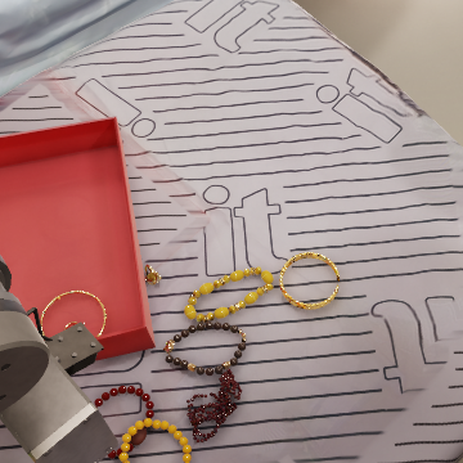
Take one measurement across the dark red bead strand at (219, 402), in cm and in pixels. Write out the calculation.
True size ≈ 5.7 cm
Opposite edges: (193, 431), (238, 383)
Size in pixels = √((238 - 193)² + (431 - 383)²) = 66 px
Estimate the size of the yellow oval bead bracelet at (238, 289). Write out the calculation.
True size ≈ 9.1 cm
Opposite edges: (185, 312), (272, 276)
Size in pixels = √((272 - 185)² + (312 - 276)²) = 94 px
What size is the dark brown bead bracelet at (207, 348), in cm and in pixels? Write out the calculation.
True size ≈ 7.5 cm
Opposite edges: (164, 348), (245, 348)
Size in pixels = 245 - 164 = 81 px
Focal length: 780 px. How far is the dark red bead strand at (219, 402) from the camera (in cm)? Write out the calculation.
Depth = focal length · true size / size in pixels = 780 · 5.7 / 66 = 67.4 cm
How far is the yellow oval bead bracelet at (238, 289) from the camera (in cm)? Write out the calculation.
Depth = focal length · true size / size in pixels = 780 · 9.1 / 94 = 75.5 cm
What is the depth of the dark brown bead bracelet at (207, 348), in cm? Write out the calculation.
Depth = focal length · true size / size in pixels = 780 · 7.5 / 81 = 72.2 cm
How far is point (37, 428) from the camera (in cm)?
44.0
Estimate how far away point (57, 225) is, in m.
0.787
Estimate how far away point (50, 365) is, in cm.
45.8
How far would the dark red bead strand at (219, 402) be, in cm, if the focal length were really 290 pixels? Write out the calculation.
Depth = focal length · true size / size in pixels = 290 · 5.7 / 66 = 25.0 cm
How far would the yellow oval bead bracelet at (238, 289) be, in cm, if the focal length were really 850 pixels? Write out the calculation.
Depth = focal length · true size / size in pixels = 850 · 9.1 / 94 = 82.3 cm
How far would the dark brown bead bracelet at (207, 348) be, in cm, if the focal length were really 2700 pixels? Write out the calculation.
Depth = focal length · true size / size in pixels = 2700 · 7.5 / 81 = 250.0 cm
